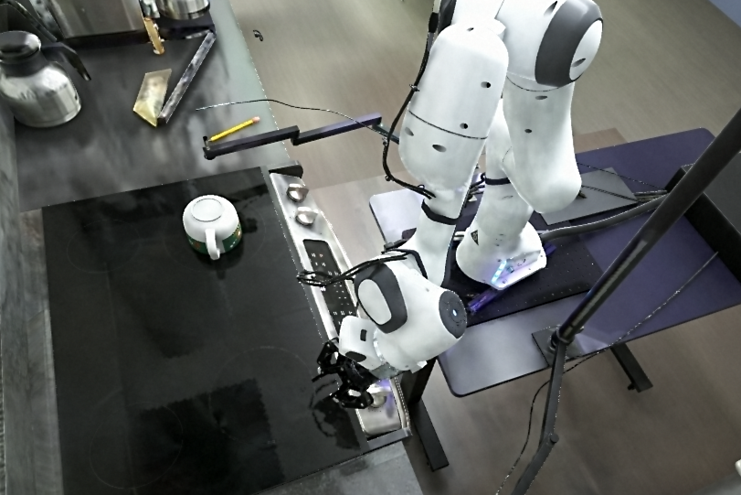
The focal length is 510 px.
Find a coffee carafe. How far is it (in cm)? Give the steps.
Position in the image: (37, 68)
Endpoints: (1, 96), (75, 52)
Size in the image = √((75 − 1)² + (96 − 52)²) = 86 px
Actual size ≈ 20.6 cm
Depth = focal length × actual size ÷ size in the image = 510 × 20.6 ÷ 86 = 122.2 cm
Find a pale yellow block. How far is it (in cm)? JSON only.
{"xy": [150, 104], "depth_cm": 137.7}
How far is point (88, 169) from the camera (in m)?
1.26
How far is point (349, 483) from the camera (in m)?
0.95
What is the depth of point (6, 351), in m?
0.92
